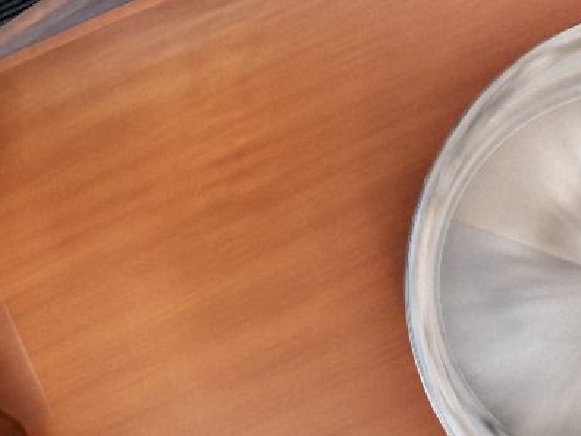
(1) Is the spot at (417, 81) in excess of 10 inches from the lens?
A) Yes B) No
Solution: B
(2) Estimate the camera's range to the spot at (495, 297).
A) 4.1 inches B) 7.5 inches
Solution: B
(3) Not the pixel distance, the real one: how far is the spot at (371, 402) from the spot at (417, 81)?
A) 1.3 inches B) 2.6 inches
Solution: B
(4) Say the depth of the spot at (547, 0).
A) 13.2 inches B) 7.7 inches
Solution: B
(5) How far is it from the spot at (547, 0) over to the spot at (495, 297)?
A) 2.4 inches B) 1.1 inches
Solution: A
(6) please estimate depth for the spot at (104, 137)
A) 14.1 inches B) 7.6 inches
Solution: B
